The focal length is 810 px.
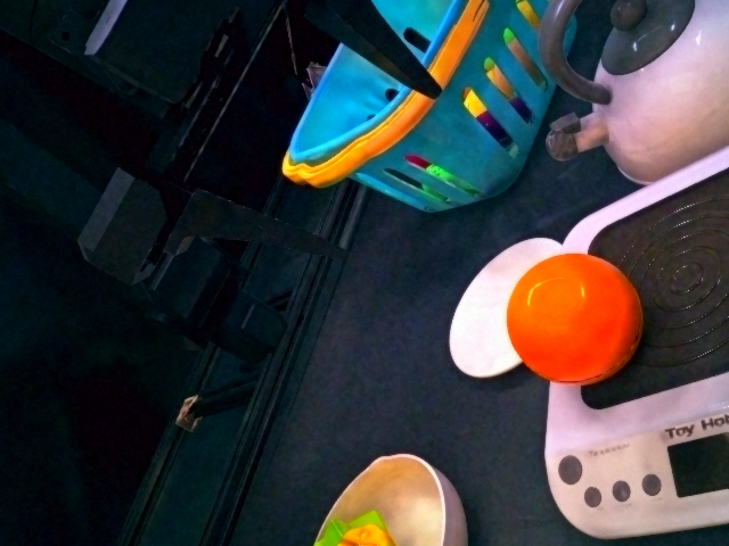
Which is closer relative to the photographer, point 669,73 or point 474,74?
point 669,73

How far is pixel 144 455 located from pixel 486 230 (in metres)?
0.457

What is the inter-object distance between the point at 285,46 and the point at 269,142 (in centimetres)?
13.7

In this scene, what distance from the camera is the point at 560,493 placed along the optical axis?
37.2 cm

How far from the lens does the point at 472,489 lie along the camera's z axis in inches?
18.15

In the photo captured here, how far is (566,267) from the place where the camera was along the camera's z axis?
1.188 feet

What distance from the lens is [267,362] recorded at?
734 mm

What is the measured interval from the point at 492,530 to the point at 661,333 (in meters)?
0.143

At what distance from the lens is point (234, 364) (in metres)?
0.848

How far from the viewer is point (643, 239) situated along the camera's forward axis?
41.2 centimetres

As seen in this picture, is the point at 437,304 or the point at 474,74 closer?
the point at 474,74

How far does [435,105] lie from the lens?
53.5 cm

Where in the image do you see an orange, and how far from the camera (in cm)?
[608, 373], 36.1 cm

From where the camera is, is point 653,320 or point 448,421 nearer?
point 653,320

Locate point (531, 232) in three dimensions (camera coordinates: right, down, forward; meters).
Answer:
(0.114, -0.028, 0.554)

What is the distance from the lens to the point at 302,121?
0.660 meters

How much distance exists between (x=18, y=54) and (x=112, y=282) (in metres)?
0.259

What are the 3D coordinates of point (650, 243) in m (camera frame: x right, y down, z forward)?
(0.143, -0.015, 0.405)
